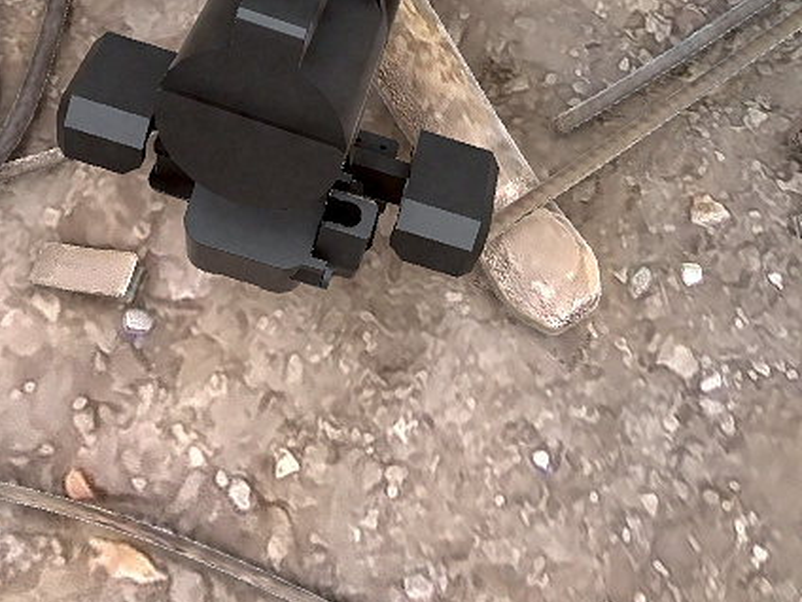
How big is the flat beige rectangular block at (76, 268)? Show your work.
True span ≈ 5.2 cm
Edge pixels: (34, 263), (131, 275)
Span in the image = sqrt((131 - 34)^2 + (275 - 263)^2) = 98 px
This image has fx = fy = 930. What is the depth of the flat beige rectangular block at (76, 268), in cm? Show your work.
Distance = focal length * true span / span in the image = 930 * 5.2 / 98 = 49.3 cm
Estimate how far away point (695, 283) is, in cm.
51.2
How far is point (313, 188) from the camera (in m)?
0.278
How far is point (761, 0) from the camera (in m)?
0.536
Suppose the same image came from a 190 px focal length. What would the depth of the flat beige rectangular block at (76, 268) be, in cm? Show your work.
Distance = focal length * true span / span in the image = 190 * 5.2 / 98 = 10.1 cm
